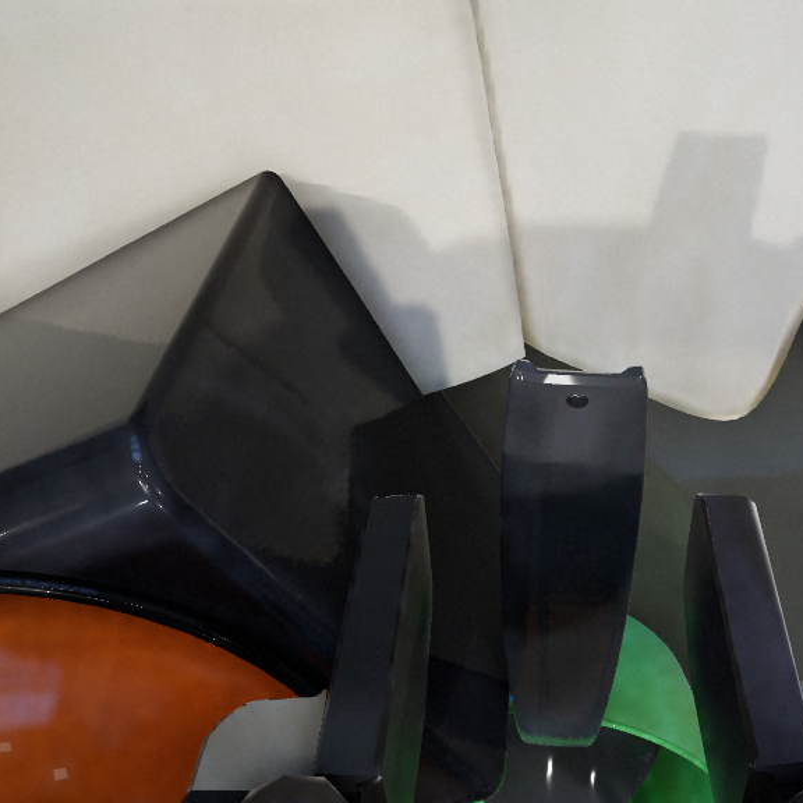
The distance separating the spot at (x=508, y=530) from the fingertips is 1.5 cm.
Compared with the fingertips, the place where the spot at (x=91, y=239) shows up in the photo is higher.
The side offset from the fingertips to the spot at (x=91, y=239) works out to 8.6 cm to the left.
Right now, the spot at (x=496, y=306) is 7.1 cm from the gripper tips.
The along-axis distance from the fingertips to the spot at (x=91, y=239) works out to 7.2 cm.
